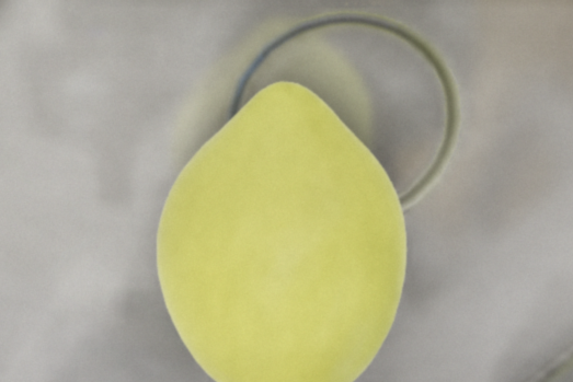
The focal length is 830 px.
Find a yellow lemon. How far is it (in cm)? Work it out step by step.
Position in the image: (241, 275)
Edges: (190, 161), (377, 352)
Apparent size = √((377 - 190)² + (352 - 161)²) = 267 px
Real size ≈ 4.1 cm
Depth = focal length · real size / apparent size = 830 · 4.1 / 267 = 12.7 cm
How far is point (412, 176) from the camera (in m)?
0.15
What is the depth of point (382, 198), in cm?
12.2
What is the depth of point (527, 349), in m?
0.17
